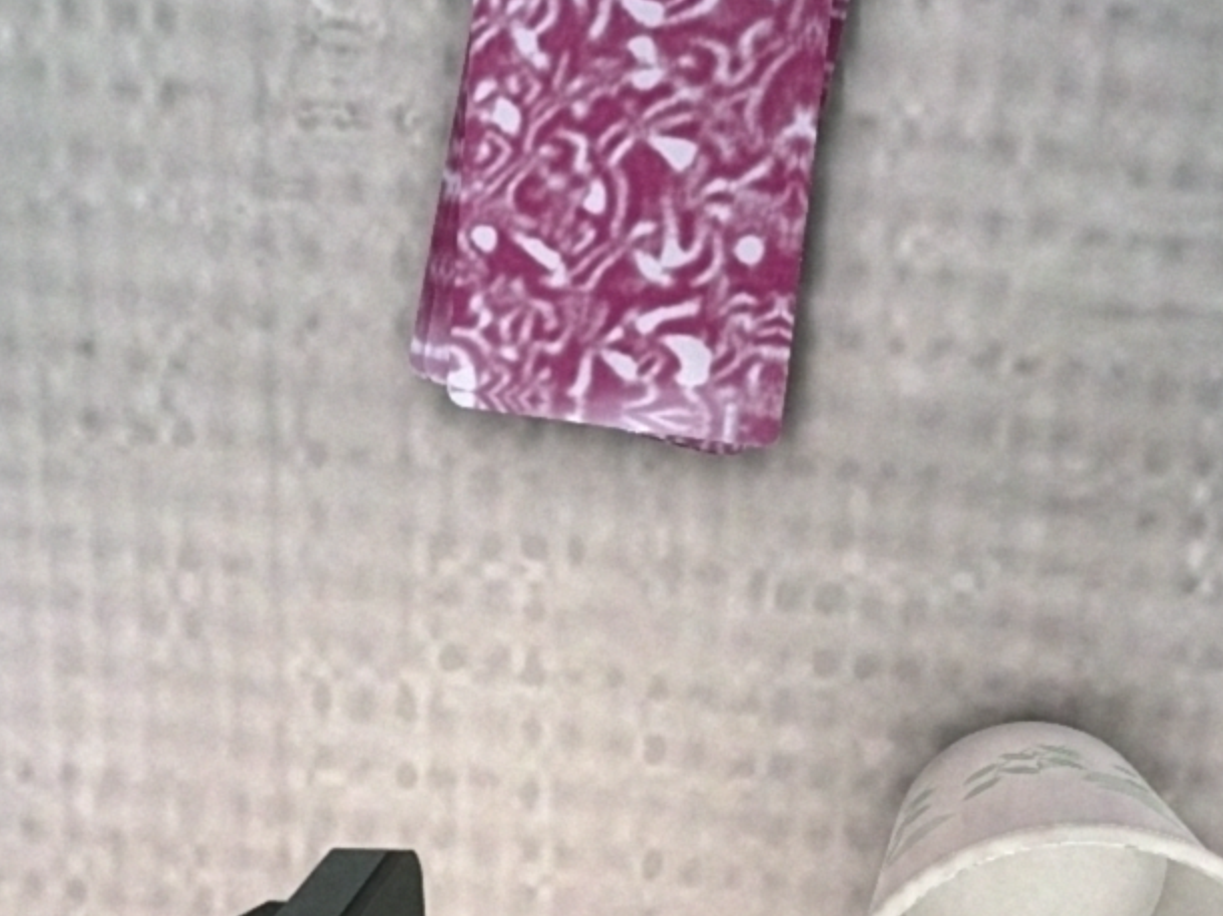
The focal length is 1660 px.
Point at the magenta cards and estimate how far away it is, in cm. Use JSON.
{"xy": [634, 37], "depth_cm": 26.6}
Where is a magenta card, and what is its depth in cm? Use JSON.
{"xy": [442, 315], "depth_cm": 28.1}
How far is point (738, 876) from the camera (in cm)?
31.2
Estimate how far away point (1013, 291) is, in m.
0.282
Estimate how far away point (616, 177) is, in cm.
27.2
